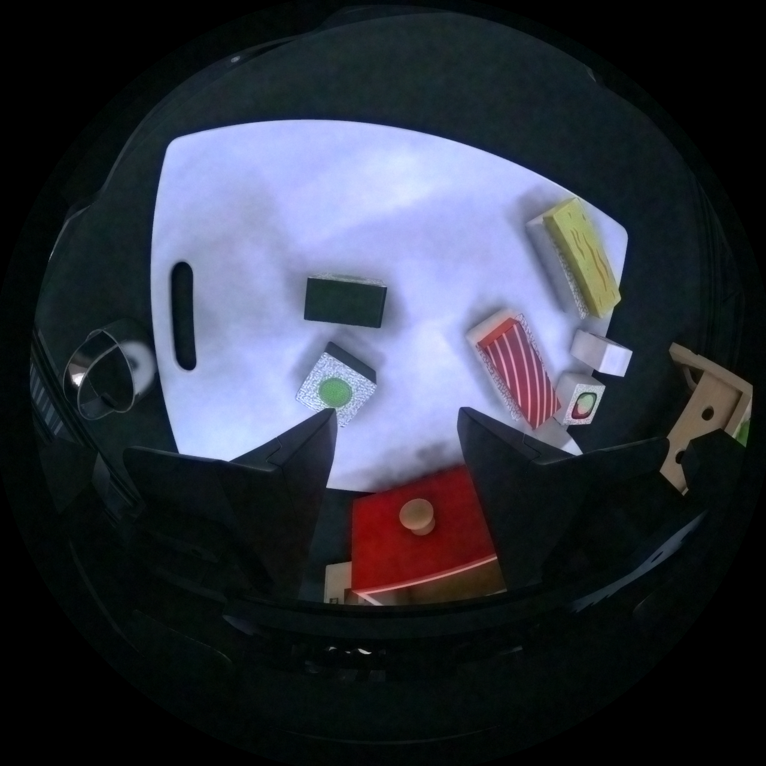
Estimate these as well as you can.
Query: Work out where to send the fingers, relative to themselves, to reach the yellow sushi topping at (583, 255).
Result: 4.3 in to the right; 3.2 in up; 1.4 in forward
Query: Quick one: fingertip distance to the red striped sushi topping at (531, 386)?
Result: approximately 3.7 in
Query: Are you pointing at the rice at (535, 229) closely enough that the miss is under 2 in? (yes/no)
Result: no
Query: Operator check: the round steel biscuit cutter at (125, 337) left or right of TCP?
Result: left
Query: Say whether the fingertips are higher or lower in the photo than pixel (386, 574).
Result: higher
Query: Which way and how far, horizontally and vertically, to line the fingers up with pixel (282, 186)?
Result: 2.6 in to the left; 4.6 in up
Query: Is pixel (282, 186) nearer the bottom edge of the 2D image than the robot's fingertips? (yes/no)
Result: no
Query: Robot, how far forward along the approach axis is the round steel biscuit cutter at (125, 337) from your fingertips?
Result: approximately 1.6 in
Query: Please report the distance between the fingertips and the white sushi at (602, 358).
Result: approximately 5.8 in
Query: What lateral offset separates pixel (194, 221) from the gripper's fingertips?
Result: 5.0 in to the left
